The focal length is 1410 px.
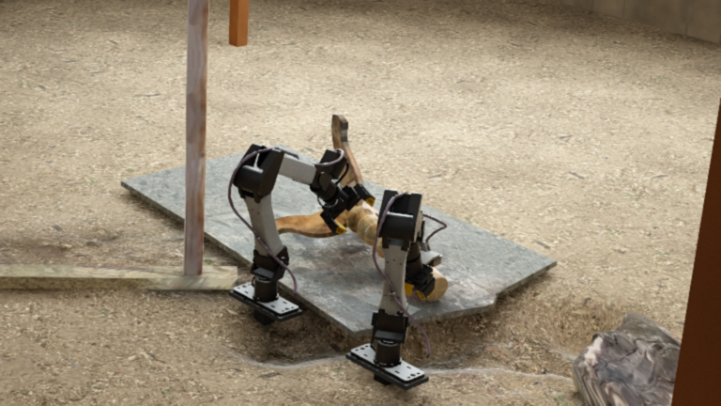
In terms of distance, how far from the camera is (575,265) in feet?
13.927

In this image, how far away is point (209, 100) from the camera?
5.581m

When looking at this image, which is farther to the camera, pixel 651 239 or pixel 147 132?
pixel 147 132

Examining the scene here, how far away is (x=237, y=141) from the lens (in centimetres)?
512.7

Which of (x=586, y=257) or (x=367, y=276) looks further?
(x=586, y=257)

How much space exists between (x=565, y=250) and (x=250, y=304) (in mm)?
1107

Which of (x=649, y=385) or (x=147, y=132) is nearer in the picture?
(x=649, y=385)

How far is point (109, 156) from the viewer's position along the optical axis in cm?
488.7

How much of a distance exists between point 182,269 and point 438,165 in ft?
4.527

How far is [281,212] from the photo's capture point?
4383 mm

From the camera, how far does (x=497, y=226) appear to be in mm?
4507

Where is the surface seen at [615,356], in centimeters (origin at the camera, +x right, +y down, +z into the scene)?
(62.6, 37.7, 346.8)

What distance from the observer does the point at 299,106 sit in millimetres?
5575

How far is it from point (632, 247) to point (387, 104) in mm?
1563

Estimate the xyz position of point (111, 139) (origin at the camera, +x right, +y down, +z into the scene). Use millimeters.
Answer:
(-893, -227, 5056)

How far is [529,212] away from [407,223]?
1420 mm

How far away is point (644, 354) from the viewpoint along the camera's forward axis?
3.456 meters
